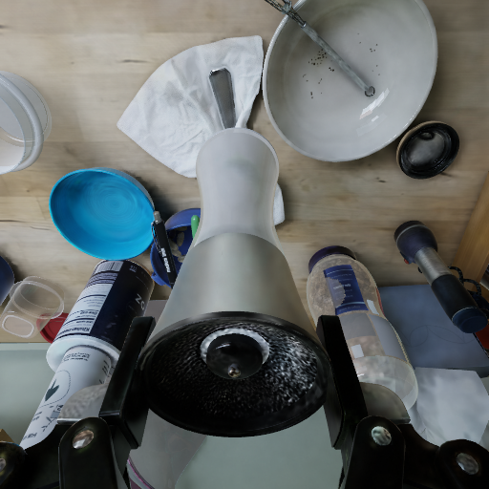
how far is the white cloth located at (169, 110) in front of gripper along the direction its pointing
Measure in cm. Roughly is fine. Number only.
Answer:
28
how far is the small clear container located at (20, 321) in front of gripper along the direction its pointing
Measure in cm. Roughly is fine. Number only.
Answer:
22
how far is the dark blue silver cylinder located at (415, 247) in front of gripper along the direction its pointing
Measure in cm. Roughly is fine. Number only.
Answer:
23
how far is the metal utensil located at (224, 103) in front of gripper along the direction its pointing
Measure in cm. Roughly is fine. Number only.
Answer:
27
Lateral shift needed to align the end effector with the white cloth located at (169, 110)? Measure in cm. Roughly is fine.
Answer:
7 to the left
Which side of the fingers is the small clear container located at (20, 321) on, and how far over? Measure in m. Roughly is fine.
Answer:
0.29 to the left
